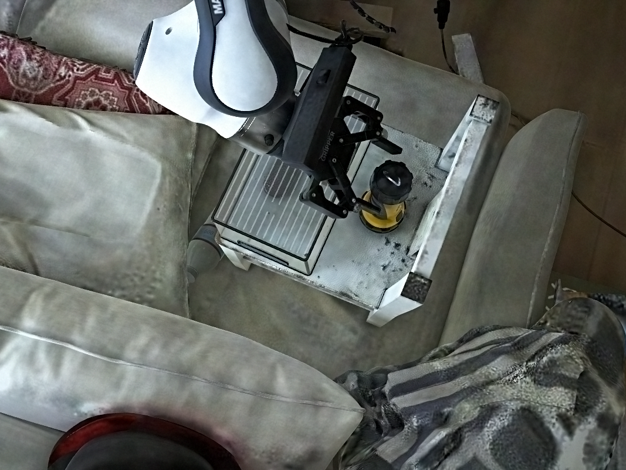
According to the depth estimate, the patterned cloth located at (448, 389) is 41 inches from the camera.
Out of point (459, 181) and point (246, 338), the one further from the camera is point (246, 338).
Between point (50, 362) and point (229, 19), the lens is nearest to point (229, 19).
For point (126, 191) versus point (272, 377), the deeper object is point (126, 191).
